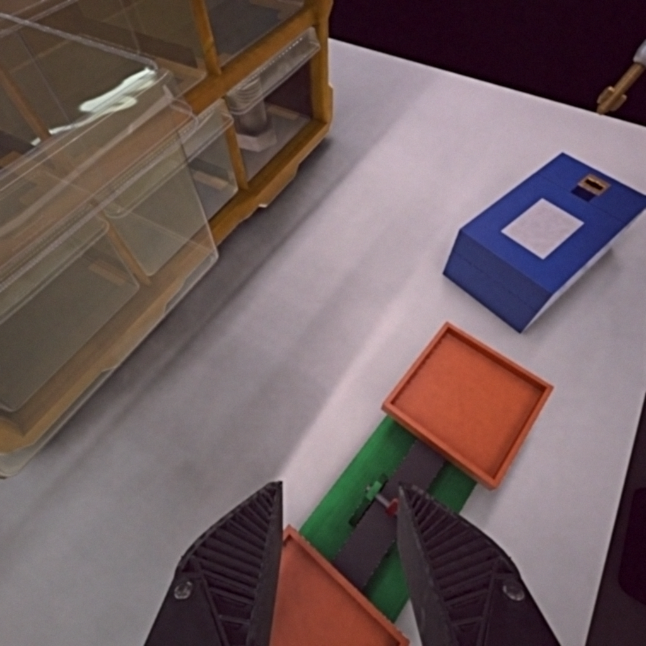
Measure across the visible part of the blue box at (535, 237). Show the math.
Physical size ≈ 13.9 cm
Endpoints: (473, 297), (603, 173)
Size in pixels = sqrt((603 - 473)^2 + (297 - 173)^2) = 180 px
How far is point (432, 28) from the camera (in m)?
1.179
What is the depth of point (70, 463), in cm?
25.0
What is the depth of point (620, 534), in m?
0.544
